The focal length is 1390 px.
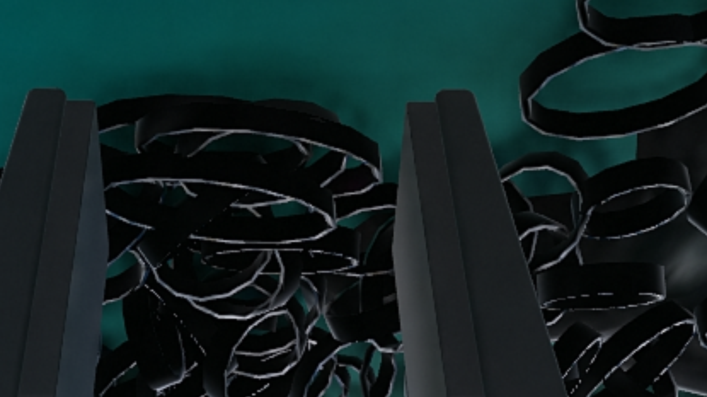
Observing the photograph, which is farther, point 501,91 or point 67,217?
point 501,91

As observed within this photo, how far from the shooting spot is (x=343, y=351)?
0.263 metres

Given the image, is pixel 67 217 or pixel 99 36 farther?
pixel 99 36

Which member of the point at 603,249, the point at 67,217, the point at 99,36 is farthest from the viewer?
the point at 603,249

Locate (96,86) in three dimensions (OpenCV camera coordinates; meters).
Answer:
(-0.036, -0.016, 0.189)

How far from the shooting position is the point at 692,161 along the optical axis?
0.661 ft

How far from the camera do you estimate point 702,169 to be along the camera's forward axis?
20.2 centimetres

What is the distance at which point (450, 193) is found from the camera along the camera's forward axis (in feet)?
0.443

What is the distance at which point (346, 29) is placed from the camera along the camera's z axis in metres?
0.182

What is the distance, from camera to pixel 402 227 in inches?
5.86

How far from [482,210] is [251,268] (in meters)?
0.081

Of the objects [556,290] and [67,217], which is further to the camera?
[556,290]

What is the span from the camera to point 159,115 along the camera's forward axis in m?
0.183

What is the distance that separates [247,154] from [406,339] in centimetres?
6.1

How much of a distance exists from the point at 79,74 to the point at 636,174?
0.077 m

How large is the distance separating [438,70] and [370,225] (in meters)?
0.040

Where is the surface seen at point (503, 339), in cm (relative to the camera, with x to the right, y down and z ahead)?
(1.3, 1.2, 12.0)

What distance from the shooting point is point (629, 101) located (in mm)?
198

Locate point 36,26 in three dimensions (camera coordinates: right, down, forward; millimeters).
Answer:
(-41, -22, 178)

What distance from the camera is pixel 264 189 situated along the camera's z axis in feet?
0.613

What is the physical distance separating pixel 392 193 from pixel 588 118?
31mm

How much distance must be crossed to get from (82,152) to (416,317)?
3.7cm

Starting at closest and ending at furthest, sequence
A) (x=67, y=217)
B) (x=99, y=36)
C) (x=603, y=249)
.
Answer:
(x=67, y=217)
(x=99, y=36)
(x=603, y=249)
